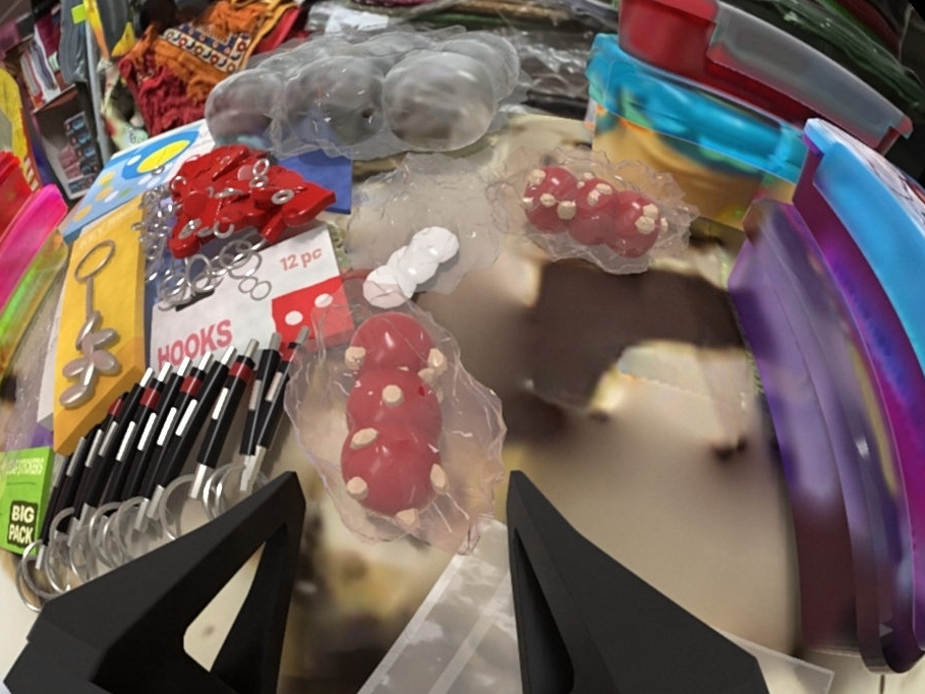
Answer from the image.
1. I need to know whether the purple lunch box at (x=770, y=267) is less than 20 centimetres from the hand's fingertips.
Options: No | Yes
Yes
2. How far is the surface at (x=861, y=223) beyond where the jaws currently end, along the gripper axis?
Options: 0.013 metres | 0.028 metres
0.013 metres
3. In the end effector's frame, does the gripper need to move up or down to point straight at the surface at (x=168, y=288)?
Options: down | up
up
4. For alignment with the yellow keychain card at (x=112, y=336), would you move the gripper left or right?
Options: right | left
left
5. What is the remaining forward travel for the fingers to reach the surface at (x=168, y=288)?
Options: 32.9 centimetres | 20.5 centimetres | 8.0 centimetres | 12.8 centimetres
8.0 centimetres
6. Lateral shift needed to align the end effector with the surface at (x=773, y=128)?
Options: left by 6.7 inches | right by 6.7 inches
right by 6.7 inches
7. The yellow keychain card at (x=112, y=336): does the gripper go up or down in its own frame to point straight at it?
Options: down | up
up
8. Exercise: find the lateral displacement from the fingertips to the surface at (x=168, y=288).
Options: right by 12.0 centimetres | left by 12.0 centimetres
left by 12.0 centimetres
